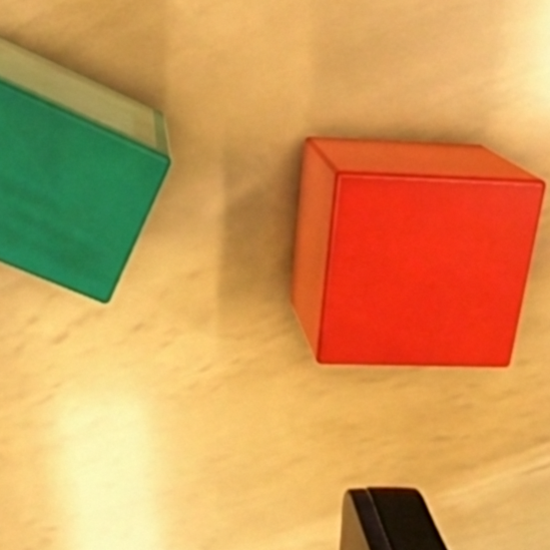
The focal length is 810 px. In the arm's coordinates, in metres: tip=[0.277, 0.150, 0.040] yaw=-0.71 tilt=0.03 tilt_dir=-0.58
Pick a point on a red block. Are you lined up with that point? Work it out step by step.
Red block: at (437, 242)
Going straight down, the gripper lands at: (115, 255)
Offset right in the picture ≈ 0.058 m
Offset up in the picture ≈ 0.013 m
Picture right, in the arm's axes = (cos(yaw), sin(yaw)) = (cos(-0.71), sin(-0.71)) = (0.758, -0.652)
Picture up, in the arm's axes = (-sin(yaw), cos(yaw)) = (0.652, 0.758)
Move = offset right · picture right + offset up · picture up = 0.058 · (0.758, -0.652) + 0.013 · (0.652, 0.758) = (0.052, -0.028) m
New position = tip + move = (0.277, 0.150) + (0.052, -0.028) = (0.329, 0.122) m
Length of the move = √(0.052² + (-0.028)²) = 0.059 m
Lined up (within 0.02 m)? 0.059 ≥ 0.02, so no
